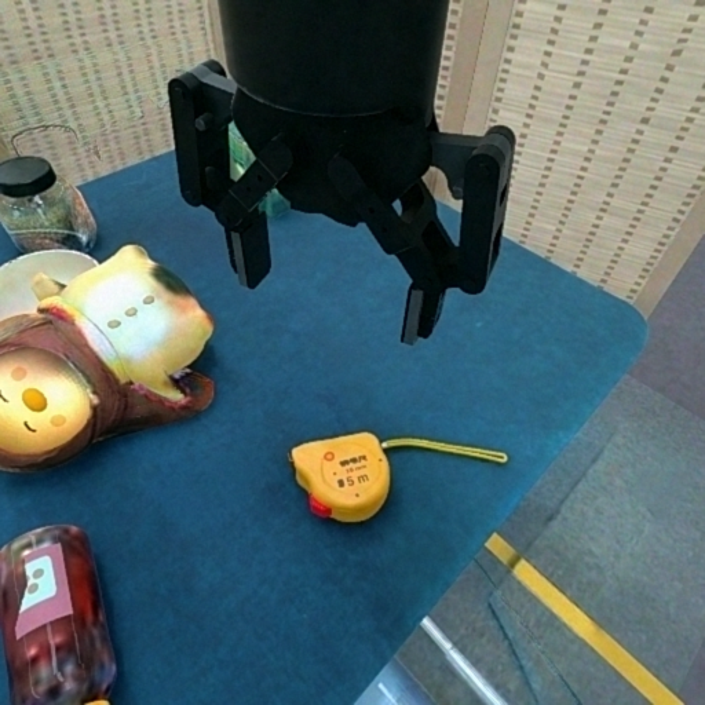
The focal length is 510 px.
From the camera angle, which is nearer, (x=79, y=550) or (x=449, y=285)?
(x=449, y=285)

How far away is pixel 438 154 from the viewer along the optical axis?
0.606 feet

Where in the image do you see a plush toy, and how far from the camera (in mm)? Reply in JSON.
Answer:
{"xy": [90, 343], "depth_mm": 414}

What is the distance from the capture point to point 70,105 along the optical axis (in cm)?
86.3

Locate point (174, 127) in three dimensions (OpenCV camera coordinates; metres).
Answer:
(-0.076, -0.096, 0.218)

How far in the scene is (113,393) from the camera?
17.19 inches

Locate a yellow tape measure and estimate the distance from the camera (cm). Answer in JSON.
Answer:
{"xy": [343, 461], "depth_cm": 42.5}

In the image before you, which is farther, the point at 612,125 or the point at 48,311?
the point at 612,125

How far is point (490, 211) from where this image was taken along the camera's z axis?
0.18m

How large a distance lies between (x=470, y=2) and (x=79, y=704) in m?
0.96

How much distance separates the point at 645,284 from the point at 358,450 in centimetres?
81.4

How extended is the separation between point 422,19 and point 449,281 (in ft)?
0.32

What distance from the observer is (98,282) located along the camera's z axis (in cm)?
43.3

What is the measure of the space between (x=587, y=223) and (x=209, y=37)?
776 mm

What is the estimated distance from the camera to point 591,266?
1.01 meters

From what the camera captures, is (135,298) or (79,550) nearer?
(79,550)

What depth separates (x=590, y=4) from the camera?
2.420 ft

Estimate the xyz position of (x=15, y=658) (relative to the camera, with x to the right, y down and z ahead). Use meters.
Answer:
(-0.202, 0.184, 0.308)

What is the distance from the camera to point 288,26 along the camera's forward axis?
14.3 cm
